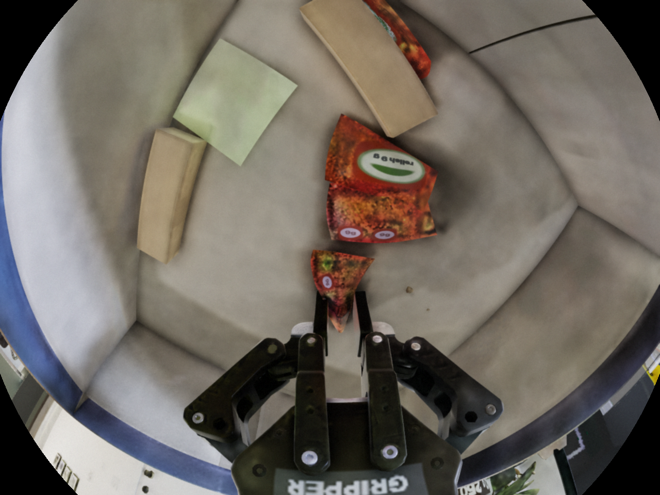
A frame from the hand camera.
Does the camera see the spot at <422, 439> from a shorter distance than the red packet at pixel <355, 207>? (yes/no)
yes
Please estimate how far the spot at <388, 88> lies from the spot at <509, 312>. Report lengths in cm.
17.9 cm
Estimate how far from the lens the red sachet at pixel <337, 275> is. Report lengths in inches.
5.4 in
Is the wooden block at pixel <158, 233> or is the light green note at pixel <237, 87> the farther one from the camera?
the wooden block
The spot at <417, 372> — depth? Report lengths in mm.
113 mm
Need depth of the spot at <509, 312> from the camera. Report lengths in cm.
15.1 cm
